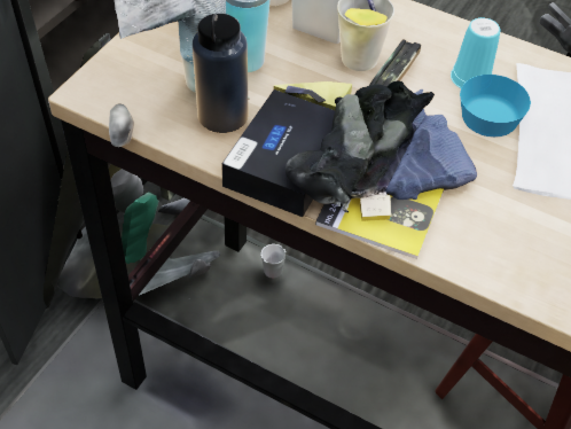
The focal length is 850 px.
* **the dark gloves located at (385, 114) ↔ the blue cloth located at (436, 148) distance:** 10 cm
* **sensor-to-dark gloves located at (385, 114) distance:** 141 cm
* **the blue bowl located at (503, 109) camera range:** 149 cm
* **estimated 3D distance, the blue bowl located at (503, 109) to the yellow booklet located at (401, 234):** 35 cm
